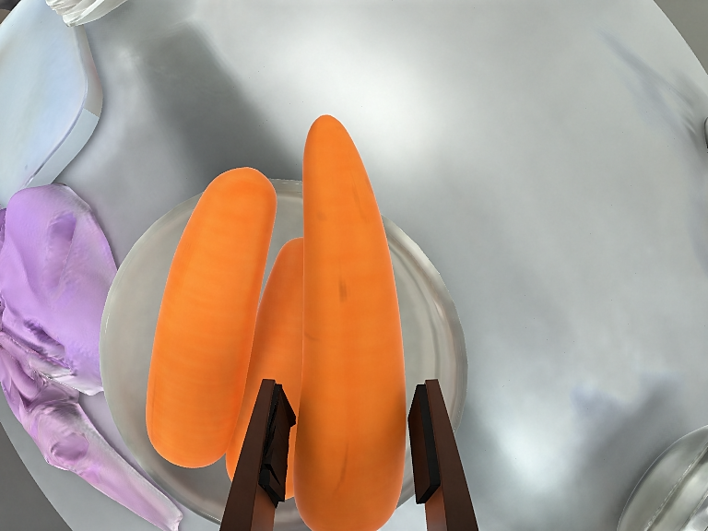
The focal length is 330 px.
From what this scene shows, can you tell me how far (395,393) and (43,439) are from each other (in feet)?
0.966

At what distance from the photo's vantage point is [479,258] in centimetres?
19.9

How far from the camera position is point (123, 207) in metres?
0.200

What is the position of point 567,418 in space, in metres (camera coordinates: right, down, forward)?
(0.164, 0.117, 0.196)

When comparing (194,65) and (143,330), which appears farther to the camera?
(194,65)

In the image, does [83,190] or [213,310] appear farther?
[83,190]

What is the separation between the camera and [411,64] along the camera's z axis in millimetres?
203

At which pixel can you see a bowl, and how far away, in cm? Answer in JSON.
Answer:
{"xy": [639, 505], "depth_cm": 15.5}

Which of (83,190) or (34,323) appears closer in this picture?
(34,323)

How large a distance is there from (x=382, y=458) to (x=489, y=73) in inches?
9.87

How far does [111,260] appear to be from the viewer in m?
0.194

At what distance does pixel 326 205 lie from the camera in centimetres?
9.5

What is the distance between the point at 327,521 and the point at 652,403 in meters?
0.305

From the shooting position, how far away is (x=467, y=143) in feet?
0.660

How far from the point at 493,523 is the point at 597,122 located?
0.341 metres

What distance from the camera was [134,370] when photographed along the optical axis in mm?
160

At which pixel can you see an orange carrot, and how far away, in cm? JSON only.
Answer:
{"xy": [344, 326], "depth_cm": 9.5}

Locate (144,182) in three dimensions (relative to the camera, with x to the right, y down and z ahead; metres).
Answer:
(-0.153, -0.060, 0.201)

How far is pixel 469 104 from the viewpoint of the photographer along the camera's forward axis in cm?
20.2
